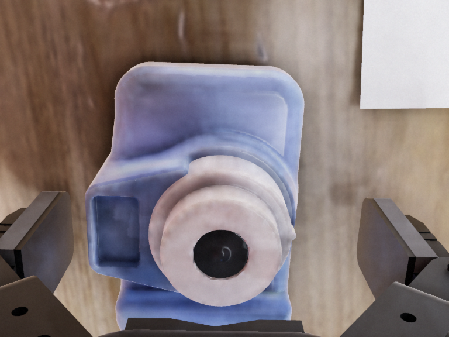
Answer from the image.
1. Tell me whether the spot at pixel (14, 113) is left or right of the end effector.
It's left for the spot at pixel (14, 113).
2. In the camera on the hand, the spot at pixel (14, 113) is how much up or down from the gripper center line?
Around 0.03 m up, I think.
3. pointing at the spot at pixel (286, 65): required horizontal and vertical move
Move the gripper 0.02 m right and 0.04 m up.
4. Q: lateral offset of the spot at pixel (16, 167) from the end effector's fingertips.
0.06 m left or so.
5. I want to know how far the spot at pixel (286, 65) is from the camera.
That's 0.15 m.
